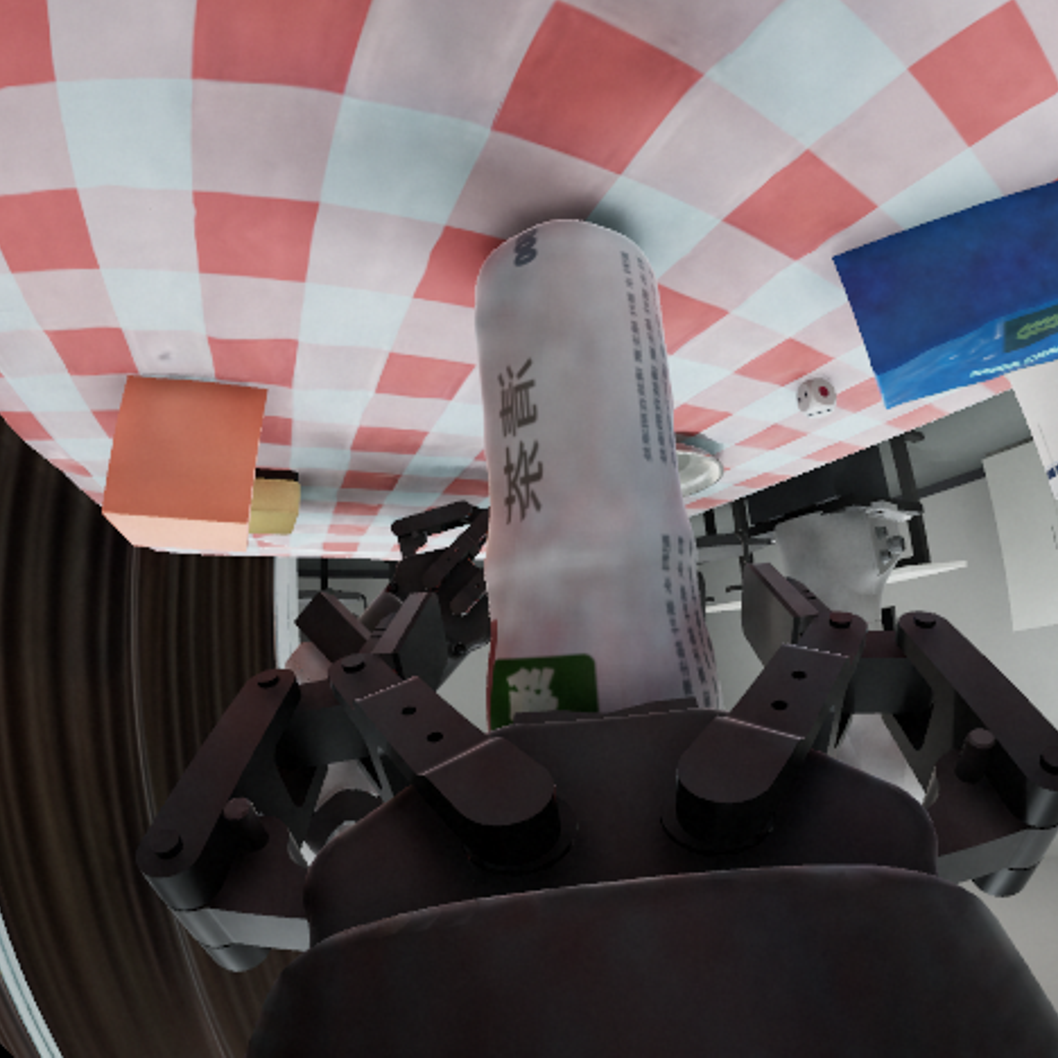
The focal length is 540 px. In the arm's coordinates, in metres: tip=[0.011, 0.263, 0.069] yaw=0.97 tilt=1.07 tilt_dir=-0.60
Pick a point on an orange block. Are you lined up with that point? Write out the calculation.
Orange block: pixel (184, 432)
Going straight down, the gripper lands at: (562, 280)
Gap right in the image ≈ -0.177 m
Gap up in the image ≈ -0.027 m
Image right, in the arm's axes = (cos(yaw), sin(yaw)) = (cos(0.97), sin(0.97)) = (0.565, 0.825)
Image up, in the arm's axes = (-sin(yaw), cos(yaw)) = (-0.825, 0.565)
Move = gap right × image right + gap up × image up = -0.177 × (0.565, 0.825) + (-0.027) × (-0.825, 0.565) = (-0.078, -0.161) m
Goal = tip + move = (0.011, 0.263) + (-0.078, -0.161) = (-0.067, 0.102) m
Distance to move = √((-0.078)² + (-0.161)²) = 0.179 m
Lined up (within 0.02 m)? 0.179 ≥ 0.02, so no
